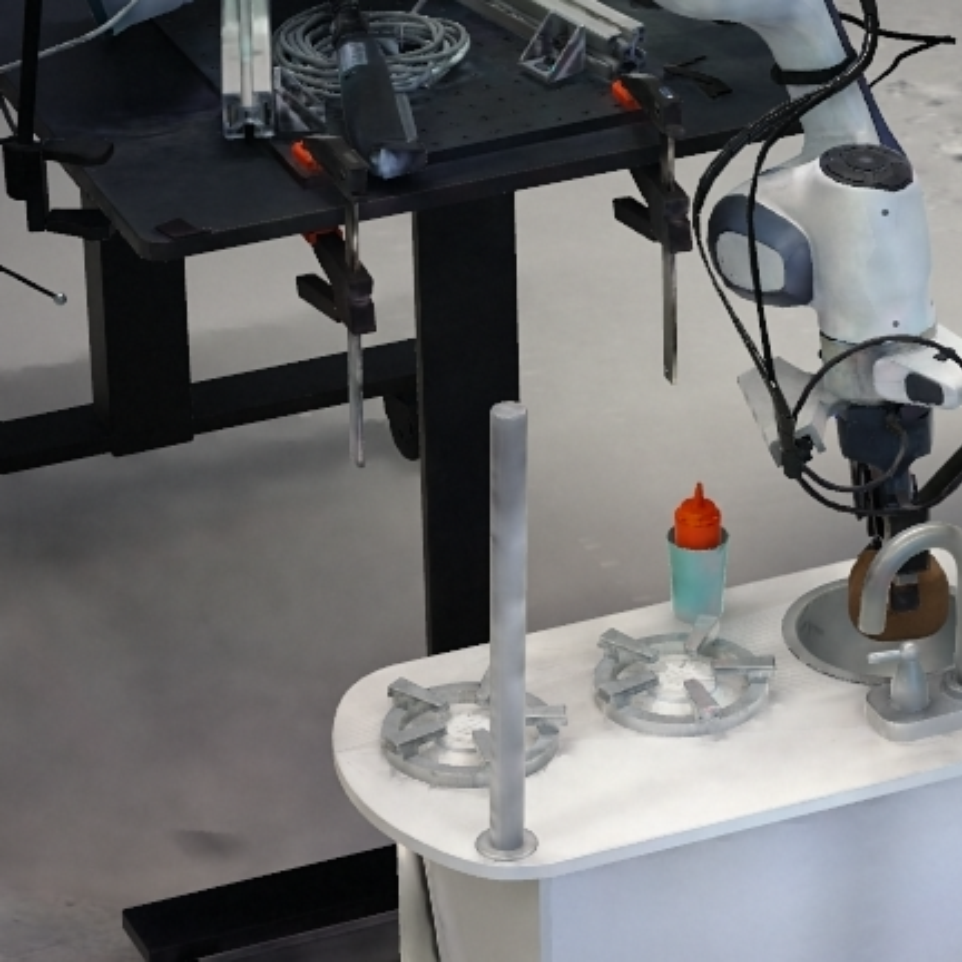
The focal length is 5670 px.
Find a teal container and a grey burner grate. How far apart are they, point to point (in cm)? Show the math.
Teal container: at (704, 589), depth ≈ 432.2 cm
Grey burner grate: at (686, 698), depth ≈ 421.1 cm
Difference across the image ≈ 8.0 cm
Depth difference = 432.2 - 421.1 = 11.1 cm
Distance = √(difference across the image² + depth difference²) = √(8.0² + 11.1²) = 13.7 cm
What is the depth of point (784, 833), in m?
4.138
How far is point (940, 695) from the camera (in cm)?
422.4
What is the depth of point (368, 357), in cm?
547.0
